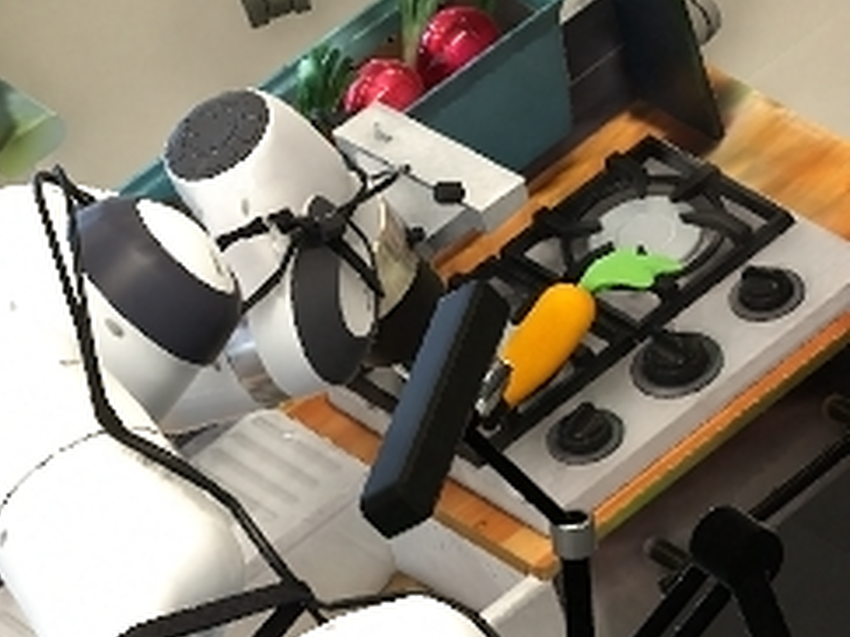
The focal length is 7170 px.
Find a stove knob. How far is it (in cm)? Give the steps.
Pixel: (687, 358)
Edge pixels: (644, 352), (709, 366)
Span in the image = sqrt((709 - 644)**2 + (366 - 352)**2) = 66 px
Real span ~ 4.2 cm
Depth = focal length * real span / span in the image = 7170 * 4.2 / 66 = 456.3 cm
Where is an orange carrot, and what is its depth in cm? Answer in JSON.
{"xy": [547, 348], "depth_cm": 441.2}
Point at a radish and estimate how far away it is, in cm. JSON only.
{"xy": [306, 92], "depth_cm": 457.9}
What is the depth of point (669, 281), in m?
4.565
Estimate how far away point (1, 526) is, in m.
3.630
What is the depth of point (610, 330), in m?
4.560
